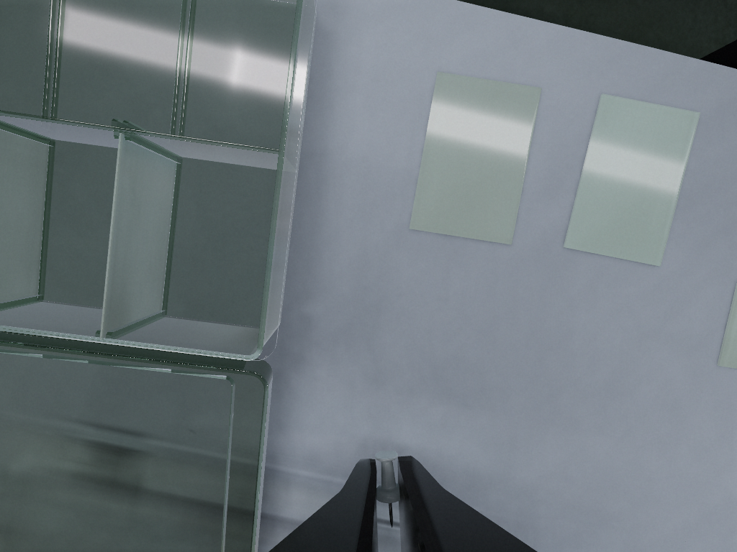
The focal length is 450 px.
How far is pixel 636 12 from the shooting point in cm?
78.7

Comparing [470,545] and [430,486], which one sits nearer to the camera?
[470,545]

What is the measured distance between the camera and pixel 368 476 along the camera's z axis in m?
0.121

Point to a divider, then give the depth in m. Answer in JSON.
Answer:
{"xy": [630, 170], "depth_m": 0.176}

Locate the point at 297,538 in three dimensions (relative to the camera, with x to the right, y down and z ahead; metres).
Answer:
(-0.014, 0.051, 0.088)

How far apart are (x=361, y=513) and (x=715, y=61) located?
46.4 centimetres

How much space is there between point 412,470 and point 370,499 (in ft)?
0.072

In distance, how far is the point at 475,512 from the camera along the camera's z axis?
0.098 meters

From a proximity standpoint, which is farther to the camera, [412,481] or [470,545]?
[412,481]

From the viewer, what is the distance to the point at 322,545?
0.085 meters

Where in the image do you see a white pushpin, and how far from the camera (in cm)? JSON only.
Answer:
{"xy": [387, 491], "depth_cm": 13.2}

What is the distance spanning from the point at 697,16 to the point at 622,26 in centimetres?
13.4

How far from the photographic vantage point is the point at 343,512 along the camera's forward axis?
99 millimetres

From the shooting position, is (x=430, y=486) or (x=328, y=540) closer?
(x=328, y=540)

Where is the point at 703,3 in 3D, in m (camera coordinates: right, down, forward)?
(0.588, -0.480, 0.789)

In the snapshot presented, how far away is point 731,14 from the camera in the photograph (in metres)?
0.792

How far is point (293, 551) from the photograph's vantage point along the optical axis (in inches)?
3.27

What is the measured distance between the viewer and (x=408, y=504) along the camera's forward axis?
0.352 ft

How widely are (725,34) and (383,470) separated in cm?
103.2
